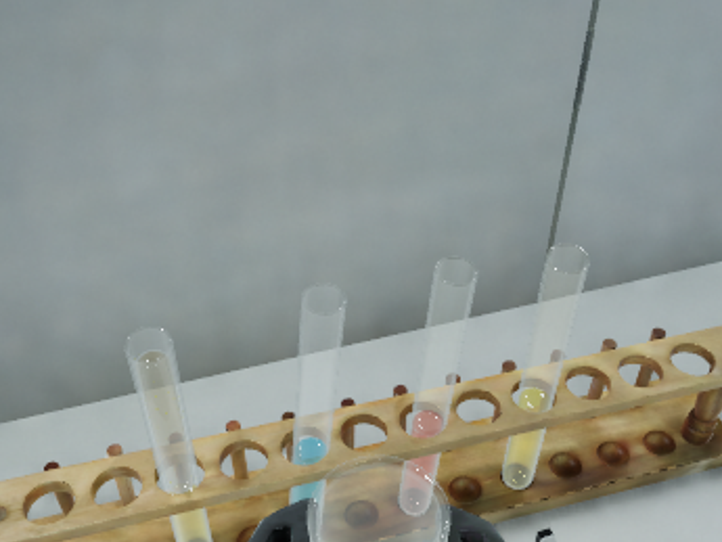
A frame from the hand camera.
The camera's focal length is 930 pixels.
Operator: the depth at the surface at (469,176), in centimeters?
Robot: 54.6
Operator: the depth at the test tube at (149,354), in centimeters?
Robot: 35.2
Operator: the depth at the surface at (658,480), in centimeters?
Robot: 51.4
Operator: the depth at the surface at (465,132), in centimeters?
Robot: 52.4
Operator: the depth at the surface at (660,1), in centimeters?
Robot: 50.5
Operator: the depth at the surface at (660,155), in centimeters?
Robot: 58.1
